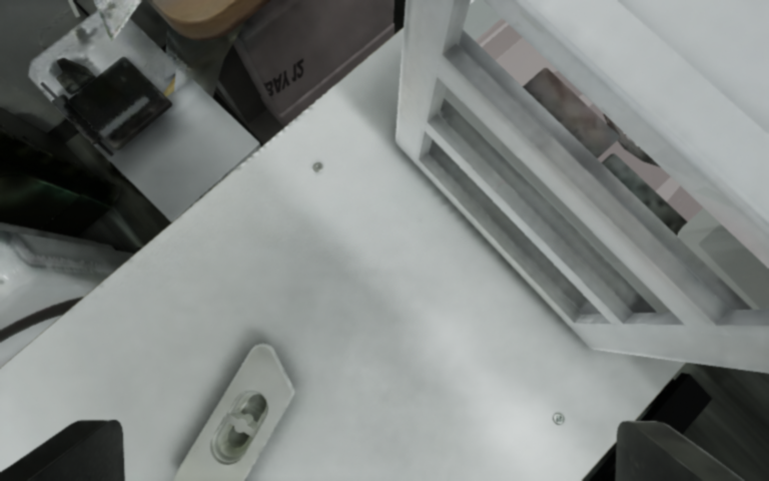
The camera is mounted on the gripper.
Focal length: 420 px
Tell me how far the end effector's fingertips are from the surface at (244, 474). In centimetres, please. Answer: 19.5cm
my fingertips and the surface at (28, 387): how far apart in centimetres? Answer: 28.6cm
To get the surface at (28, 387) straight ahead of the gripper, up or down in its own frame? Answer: down
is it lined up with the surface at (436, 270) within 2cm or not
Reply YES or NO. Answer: NO
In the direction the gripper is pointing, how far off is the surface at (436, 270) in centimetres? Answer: 19.3cm
